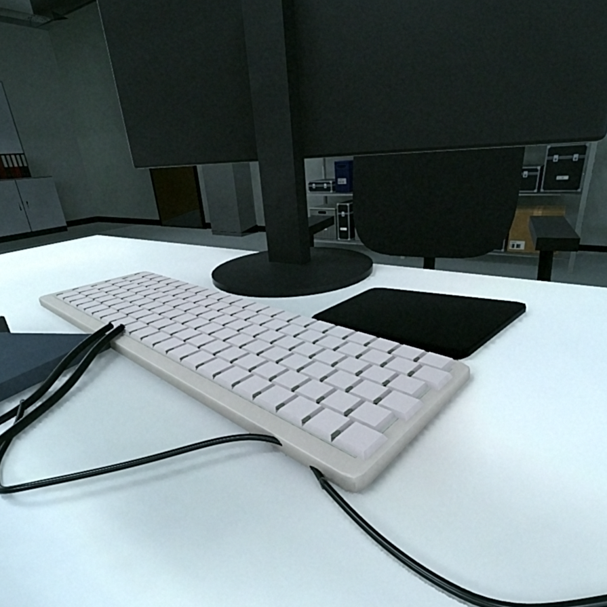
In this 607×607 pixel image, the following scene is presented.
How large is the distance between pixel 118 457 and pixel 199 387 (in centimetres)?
5.7

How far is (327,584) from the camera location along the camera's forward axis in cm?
13.2

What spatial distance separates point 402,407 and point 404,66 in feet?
1.023

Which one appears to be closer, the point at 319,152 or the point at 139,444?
the point at 139,444

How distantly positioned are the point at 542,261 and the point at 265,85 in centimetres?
74.4

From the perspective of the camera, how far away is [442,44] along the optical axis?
0.341 m

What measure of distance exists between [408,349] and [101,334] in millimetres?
231

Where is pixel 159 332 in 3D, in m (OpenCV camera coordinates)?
(-0.114, 0.024, 0.318)

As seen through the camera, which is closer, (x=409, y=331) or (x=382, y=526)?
(x=382, y=526)

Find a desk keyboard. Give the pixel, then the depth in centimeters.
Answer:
(270, 380), 24.0 centimeters

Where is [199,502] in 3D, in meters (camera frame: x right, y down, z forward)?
(-0.045, 0.086, 0.170)

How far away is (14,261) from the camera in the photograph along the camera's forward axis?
0.682 m

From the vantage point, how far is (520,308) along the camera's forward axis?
323mm

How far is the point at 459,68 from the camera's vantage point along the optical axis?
1.112 feet

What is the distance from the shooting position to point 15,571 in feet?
0.480

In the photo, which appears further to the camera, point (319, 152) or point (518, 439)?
point (319, 152)

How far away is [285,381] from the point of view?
0.235 meters

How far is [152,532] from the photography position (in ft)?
0.517
